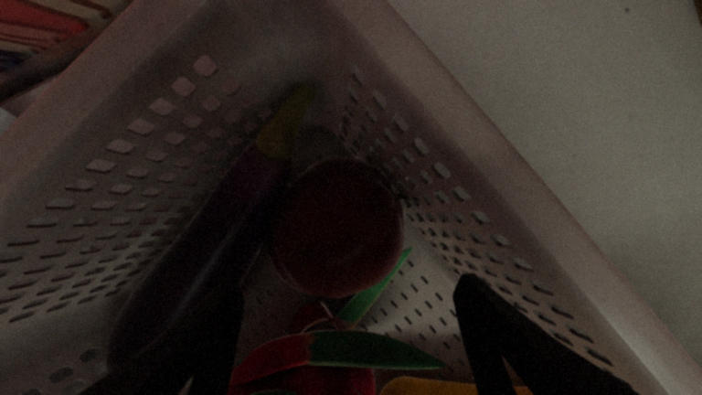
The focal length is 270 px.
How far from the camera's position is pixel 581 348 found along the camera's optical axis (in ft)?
0.329

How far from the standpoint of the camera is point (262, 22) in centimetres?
9.0

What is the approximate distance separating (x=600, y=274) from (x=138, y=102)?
0.148 m

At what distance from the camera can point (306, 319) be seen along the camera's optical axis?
18.4 centimetres

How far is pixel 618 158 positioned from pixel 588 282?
15.1cm

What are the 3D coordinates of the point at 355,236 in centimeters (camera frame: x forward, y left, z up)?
(11.6, -0.2, -1.7)

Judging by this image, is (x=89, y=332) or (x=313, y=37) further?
(x=89, y=332)

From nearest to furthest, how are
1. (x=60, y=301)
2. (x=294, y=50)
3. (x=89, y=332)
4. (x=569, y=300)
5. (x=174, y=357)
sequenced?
(x=174, y=357)
(x=569, y=300)
(x=294, y=50)
(x=60, y=301)
(x=89, y=332)

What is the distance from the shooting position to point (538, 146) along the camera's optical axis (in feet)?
0.577

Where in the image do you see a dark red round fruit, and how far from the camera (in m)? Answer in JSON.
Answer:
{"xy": [326, 252], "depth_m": 0.116}

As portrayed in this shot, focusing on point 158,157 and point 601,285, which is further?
point 158,157

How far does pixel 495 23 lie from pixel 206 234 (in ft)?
0.685

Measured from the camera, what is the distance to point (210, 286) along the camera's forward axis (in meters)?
0.140

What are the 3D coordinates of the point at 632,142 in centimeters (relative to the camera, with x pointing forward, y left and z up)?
(17.3, -17.9, 3.5)

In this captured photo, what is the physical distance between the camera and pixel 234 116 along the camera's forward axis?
0.603 feet

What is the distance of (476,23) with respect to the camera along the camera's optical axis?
171 mm

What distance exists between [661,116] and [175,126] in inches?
10.68

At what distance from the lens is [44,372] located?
0.148 m
